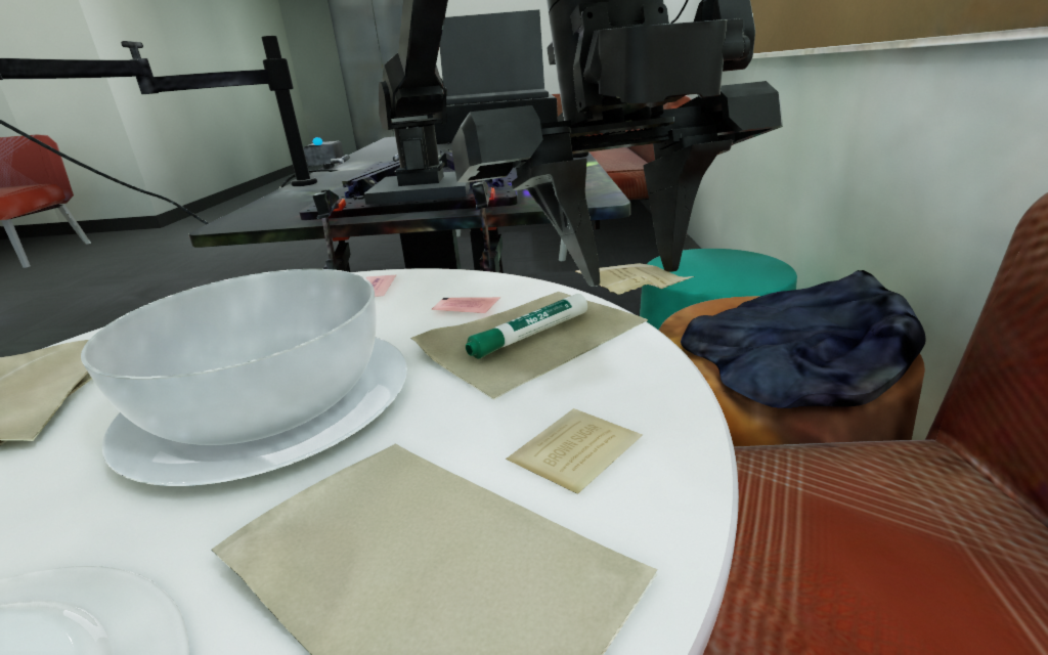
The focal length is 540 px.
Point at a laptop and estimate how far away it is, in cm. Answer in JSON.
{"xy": [468, 45], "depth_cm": 164.4}
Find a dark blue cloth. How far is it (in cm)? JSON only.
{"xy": [793, 330], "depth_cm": 92.4}
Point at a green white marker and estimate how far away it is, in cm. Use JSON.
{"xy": [574, 307], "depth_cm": 46.0}
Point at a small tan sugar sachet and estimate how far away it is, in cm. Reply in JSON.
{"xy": [636, 278], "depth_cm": 30.9}
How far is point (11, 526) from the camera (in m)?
0.286
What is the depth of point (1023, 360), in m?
0.608
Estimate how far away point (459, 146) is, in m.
0.294
